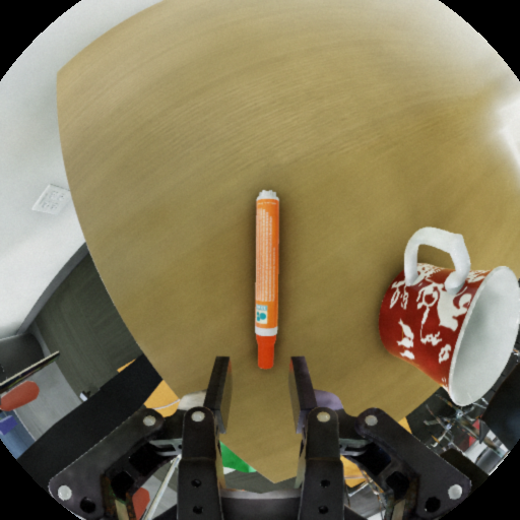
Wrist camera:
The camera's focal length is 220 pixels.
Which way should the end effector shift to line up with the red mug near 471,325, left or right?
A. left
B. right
B
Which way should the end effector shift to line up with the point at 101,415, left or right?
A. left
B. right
A
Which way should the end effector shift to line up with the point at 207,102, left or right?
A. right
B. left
B
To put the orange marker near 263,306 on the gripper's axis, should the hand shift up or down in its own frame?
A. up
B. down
A
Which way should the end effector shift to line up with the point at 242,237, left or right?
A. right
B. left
B
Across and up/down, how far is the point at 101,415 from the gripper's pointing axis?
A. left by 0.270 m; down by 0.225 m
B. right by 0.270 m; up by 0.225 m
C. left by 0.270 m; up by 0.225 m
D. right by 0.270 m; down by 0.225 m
A
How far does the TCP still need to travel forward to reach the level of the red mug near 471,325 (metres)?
0.008 m
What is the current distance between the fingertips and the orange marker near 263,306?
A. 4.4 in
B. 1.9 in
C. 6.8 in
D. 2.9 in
B
